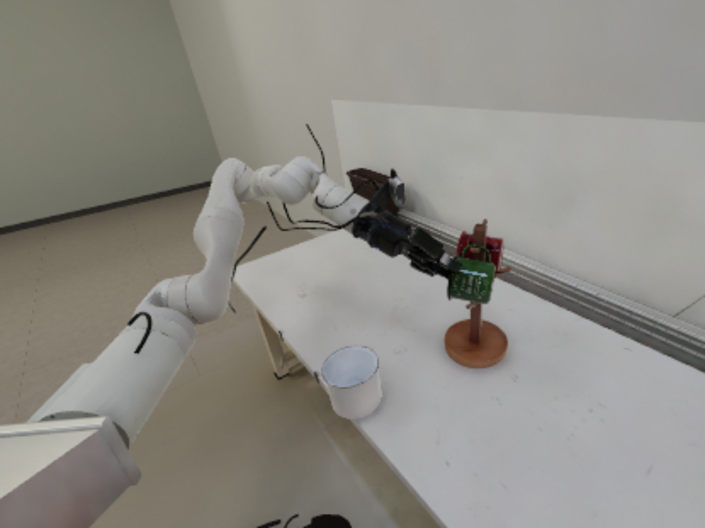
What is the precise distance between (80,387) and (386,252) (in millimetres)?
451

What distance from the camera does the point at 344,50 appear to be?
5.319 ft

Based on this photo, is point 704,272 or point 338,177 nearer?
point 704,272

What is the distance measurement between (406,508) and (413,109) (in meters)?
1.380

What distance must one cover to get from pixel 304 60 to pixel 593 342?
6.362ft

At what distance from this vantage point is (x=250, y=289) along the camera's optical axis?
1196 millimetres

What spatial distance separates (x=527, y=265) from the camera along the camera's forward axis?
1.111 m

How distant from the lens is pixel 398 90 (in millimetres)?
1409

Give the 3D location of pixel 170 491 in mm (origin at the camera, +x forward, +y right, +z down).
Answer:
(1238, -542, 710)

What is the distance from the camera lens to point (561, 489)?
1.659 ft

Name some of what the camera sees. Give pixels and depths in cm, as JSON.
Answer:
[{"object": "white mug", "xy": [357, 369], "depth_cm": 76.3}, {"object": "brown wooden mug stand", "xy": [469, 335], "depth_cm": 77.6}, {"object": "green mug", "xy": [469, 287], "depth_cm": 61.7}]

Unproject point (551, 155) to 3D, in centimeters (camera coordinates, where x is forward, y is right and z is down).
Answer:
(94.2, 59.4, -32.5)

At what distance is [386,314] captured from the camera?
0.963 m

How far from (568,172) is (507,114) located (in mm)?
267

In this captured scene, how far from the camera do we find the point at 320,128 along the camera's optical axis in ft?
6.859

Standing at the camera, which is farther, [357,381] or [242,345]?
[242,345]

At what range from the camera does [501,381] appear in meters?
0.701

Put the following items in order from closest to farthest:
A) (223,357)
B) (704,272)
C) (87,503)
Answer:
(87,503), (704,272), (223,357)
